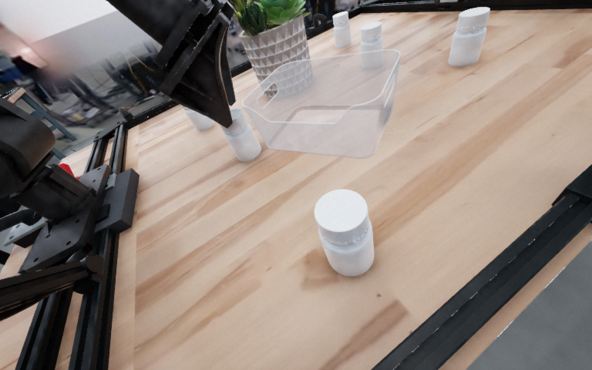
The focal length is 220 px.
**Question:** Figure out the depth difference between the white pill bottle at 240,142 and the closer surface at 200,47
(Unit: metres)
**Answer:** approx. 0.119 meters

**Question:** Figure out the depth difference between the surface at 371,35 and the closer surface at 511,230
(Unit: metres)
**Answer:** approx. 0.237 meters

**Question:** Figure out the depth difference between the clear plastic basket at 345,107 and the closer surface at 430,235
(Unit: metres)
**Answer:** approx. 0.181 meters

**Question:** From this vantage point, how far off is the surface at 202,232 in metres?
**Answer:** approx. 0.281 meters

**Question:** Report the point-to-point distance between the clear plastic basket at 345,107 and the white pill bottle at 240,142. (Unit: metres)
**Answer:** approx. 0.187 meters

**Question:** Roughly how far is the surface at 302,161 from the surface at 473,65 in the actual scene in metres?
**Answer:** approx. 0.329 meters

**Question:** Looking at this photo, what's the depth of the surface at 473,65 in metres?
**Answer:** approx. 0.368 meters

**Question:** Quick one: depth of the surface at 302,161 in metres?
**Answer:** approx. 0.322 meters

